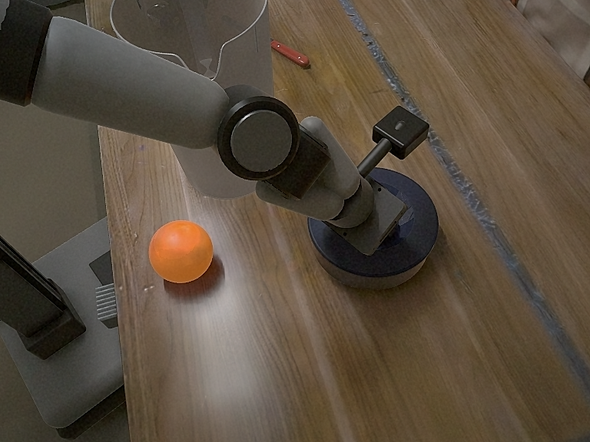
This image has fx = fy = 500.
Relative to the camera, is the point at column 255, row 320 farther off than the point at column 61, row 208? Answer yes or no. no
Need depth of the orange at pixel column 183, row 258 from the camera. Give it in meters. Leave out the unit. 0.573
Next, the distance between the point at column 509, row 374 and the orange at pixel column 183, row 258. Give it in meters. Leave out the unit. 0.382
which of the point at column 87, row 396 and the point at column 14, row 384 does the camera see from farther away point at column 14, row 384
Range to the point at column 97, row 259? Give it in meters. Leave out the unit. 1.424
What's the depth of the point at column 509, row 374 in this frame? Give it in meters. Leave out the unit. 0.542
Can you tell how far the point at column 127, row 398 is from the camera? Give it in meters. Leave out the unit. 0.554
